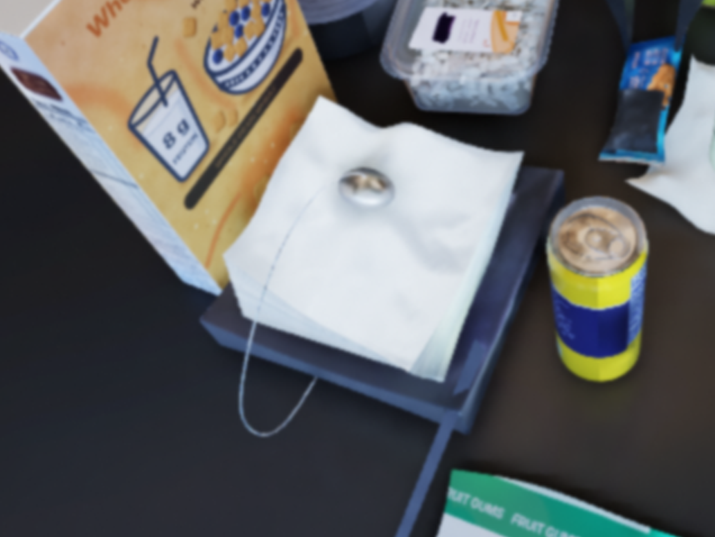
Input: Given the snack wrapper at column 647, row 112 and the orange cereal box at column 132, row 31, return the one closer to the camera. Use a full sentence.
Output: In this photo, of the snack wrapper at column 647, row 112 and the orange cereal box at column 132, row 31, the one closer to the camera is the orange cereal box.
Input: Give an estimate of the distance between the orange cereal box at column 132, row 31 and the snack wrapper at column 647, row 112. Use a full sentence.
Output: The distance from the orange cereal box at column 132, row 31 to the snack wrapper at column 647, row 112 is 16 in.
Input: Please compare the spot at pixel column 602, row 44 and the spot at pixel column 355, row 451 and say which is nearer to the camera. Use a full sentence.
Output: Of the spot at pixel column 355, row 451 and the spot at pixel column 602, row 44, the one nearer the lens is the spot at pixel column 355, row 451.
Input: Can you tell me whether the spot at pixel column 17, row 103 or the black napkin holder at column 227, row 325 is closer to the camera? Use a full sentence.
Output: Between the spot at pixel column 17, row 103 and the black napkin holder at column 227, row 325, the lens is nearest to the black napkin holder at column 227, row 325.
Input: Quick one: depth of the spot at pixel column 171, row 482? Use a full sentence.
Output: From the viewpoint of this photo, the spot at pixel column 171, row 482 is 24 in away.
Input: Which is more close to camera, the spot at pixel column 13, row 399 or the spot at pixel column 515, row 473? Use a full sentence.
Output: Of the spot at pixel column 13, row 399 and the spot at pixel column 515, row 473, the camera is closer to the spot at pixel column 515, row 473.
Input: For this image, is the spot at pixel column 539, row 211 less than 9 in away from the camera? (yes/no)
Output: No
